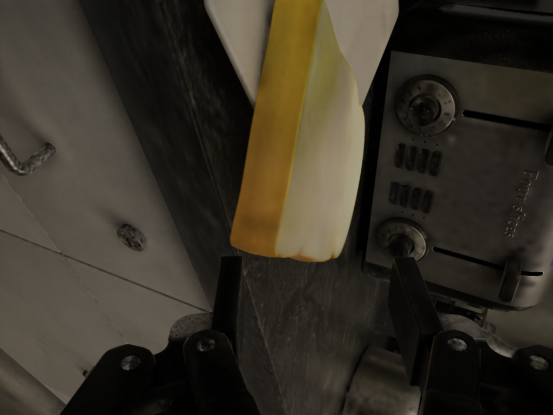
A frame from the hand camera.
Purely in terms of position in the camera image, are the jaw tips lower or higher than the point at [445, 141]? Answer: The jaw tips are lower in the camera image.
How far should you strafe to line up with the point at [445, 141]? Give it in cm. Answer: Looks like 12.8 centimetres right.
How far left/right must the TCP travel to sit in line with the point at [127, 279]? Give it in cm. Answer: From here, 13.8 centimetres left.
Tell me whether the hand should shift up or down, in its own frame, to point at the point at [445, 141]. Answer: Go down.
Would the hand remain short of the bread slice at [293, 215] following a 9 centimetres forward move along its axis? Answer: no
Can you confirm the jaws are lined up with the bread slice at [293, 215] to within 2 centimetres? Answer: yes
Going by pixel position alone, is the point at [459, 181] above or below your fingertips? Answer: In the photo, the point at [459, 181] is above the fingertips.
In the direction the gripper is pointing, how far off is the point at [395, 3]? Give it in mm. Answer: Something like 245 millimetres.
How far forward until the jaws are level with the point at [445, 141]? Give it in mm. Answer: 254 millimetres ahead.
